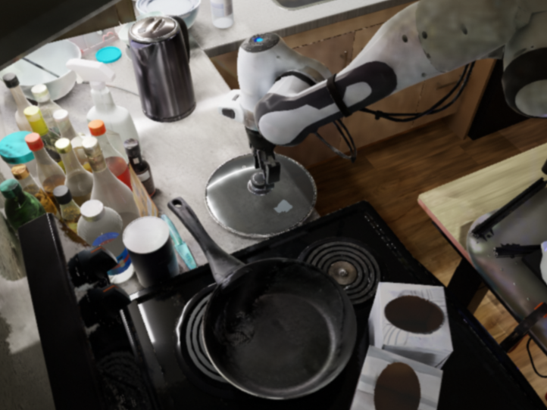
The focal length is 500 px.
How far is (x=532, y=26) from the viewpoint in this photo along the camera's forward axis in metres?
0.647

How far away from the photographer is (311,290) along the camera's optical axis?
0.941 metres

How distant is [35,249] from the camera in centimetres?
69.3

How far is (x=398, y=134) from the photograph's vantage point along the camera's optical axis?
2591 mm

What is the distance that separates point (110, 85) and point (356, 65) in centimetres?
93.8

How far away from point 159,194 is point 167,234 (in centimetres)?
26.9

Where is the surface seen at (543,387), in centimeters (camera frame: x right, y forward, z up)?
(94.7, 176.6, -64.1)

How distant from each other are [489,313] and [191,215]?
1455mm

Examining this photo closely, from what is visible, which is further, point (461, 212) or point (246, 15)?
point (246, 15)

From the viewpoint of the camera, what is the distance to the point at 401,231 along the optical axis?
2205 mm

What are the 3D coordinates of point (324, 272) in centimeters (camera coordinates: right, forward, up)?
(9.3, 91.2, -12.3)

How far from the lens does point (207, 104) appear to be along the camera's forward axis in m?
1.409

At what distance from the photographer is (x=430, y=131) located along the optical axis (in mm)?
2619

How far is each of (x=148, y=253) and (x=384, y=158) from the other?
5.827 ft

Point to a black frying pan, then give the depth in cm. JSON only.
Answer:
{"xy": [282, 314], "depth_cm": 92.2}

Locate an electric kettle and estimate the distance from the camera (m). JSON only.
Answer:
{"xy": [170, 70], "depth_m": 1.250}

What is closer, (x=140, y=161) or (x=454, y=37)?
(x=454, y=37)

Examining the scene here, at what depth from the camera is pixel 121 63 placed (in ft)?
5.042

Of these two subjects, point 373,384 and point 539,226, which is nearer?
point 373,384
